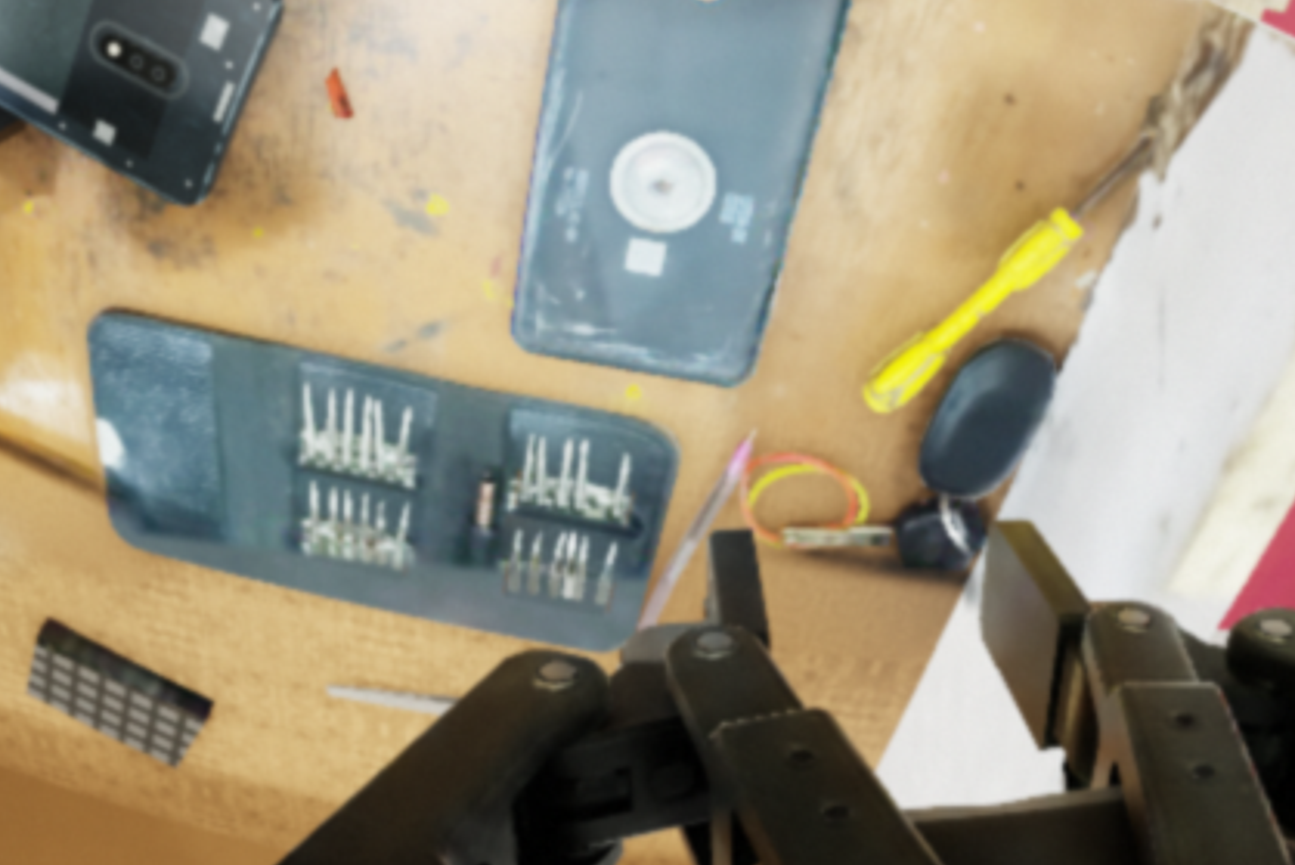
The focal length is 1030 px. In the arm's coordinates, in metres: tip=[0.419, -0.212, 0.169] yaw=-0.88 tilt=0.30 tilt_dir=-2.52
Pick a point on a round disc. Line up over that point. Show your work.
Round disc: pixel (645, 165)
Spot straight below the gripper: (796, 207)
Gap right in the picture ≈ -0.044 m
Gap up in the picture ≈ 0.014 m
Picture right, in the arm's axes = (cos(yaw), sin(yaw)) = (cos(-0.88), sin(-0.88)) = (0.637, -0.771)
Picture up, in the arm's axes = (-sin(yaw), cos(yaw)) = (0.771, 0.637)
Move = gap right · picture right + gap up · picture up = -0.044 · (0.637, -0.771) + 0.014 · (0.771, 0.637) = (-0.017, 0.043) m
Target = tip + move = (0.419, -0.212) + (-0.017, 0.043) = (0.402, -0.169) m
Length of the move = √((-0.017)² + 0.043²) = 0.046 m
Lined up before moving (within 0.02 m)? 0.046 ≥ 0.02, so no
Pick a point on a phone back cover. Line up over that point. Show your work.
Phone back cover: pixel (645, 299)
Spot straight below the gripper: (796, 207)
Gap right in the picture ≈ -0.045 m
Gap up in the picture ≈ -0.030 m
Picture right, in the arm's axes = (cos(yaw), sin(yaw)) = (cos(-0.88), sin(-0.88)) = (0.637, -0.771)
Picture up, in the arm's axes = (-sin(yaw), cos(yaw)) = (0.771, 0.637)
Move = gap right · picture right + gap up · picture up = -0.045 · (0.637, -0.771) + (-0.030) · (0.771, 0.637) = (-0.052, 0.016) m
Target = tip + move = (0.419, -0.212) + (-0.052, 0.016) = (0.367, -0.196) m
Length of the move = √((-0.052)² + 0.016²) = 0.054 m
Lined up before moving (within 0.02 m)? 0.054 ≥ 0.02, so no
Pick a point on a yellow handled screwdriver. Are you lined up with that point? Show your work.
Yellow handled screwdriver: pixel (915, 367)
Spot straight below the gripper: (796, 207)
Gap right in the picture ≈ 0.038 m
Gap up in the picture ≈ -0.048 m
Picture right, in the arm's axes = (cos(yaw), sin(yaw)) = (cos(-0.88), sin(-0.88)) = (0.637, -0.771)
Picture up, in the arm's axes = (-sin(yaw), cos(yaw)) = (0.771, 0.637)
Move = gap right · picture right + gap up · picture up = 0.038 · (0.637, -0.771) + (-0.048) · (0.771, 0.637) = (-0.013, -0.060) m
Target = tip + move = (0.419, -0.212) + (-0.013, -0.060) = (0.406, -0.272) m
Length of the move = √((-0.013)² + (-0.060)²) = 0.061 m
Lined up (within 0.02 m)? 0.061 ≥ 0.02, so no
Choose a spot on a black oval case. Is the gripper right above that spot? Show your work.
Black oval case: pixel (974, 416)
Spot straight below the gripper: (796, 207)
Gap right in the picture ≈ 0.059 m
Gap up in the picture ≈ -0.065 m
Picture right, in the arm's axes = (cos(yaw), sin(yaw)) = (cos(-0.88), sin(-0.88)) = (0.637, -0.771)
Picture up, in the arm's axes = (-sin(yaw), cos(yaw)) = (0.771, 0.637)
Move = gap right · picture right + gap up · picture up = 0.059 · (0.637, -0.771) + (-0.065) · (0.771, 0.637) = (-0.013, -0.087) m
Target = tip + move = (0.419, -0.212) + (-0.013, -0.087) = (0.406, -0.299) m
Length of the move = √((-0.013)² + (-0.087)²) = 0.088 m
Lined up (within 0.02 m)? 0.088 ≥ 0.02, so no
